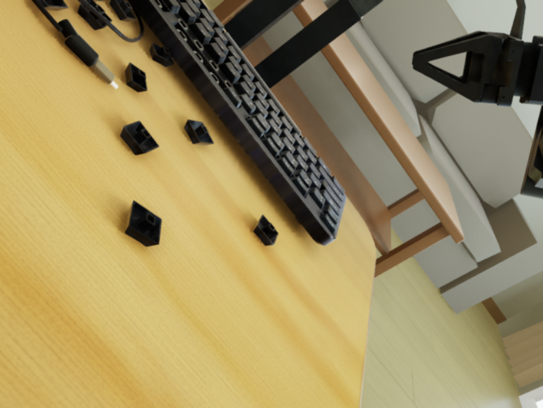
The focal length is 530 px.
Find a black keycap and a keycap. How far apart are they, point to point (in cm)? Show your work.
Black keycap: at (162, 58), depth ~ 36.8 cm
Keycap: at (141, 146), depth ~ 29.4 cm
Offset in the image plane ~ 7.0 cm
Depth offset = 36.8 - 29.4 = 7.4 cm
Straight-line distance = sqrt(offset in the image plane**2 + depth offset**2) = sqrt(7.0**2 + 7.4**2) = 10.2 cm
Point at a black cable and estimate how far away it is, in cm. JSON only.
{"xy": [87, 58], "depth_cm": 28.9}
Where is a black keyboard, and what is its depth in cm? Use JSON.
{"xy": [246, 106], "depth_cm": 40.9}
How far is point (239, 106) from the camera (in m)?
0.402
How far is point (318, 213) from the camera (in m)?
0.417
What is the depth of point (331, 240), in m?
0.412
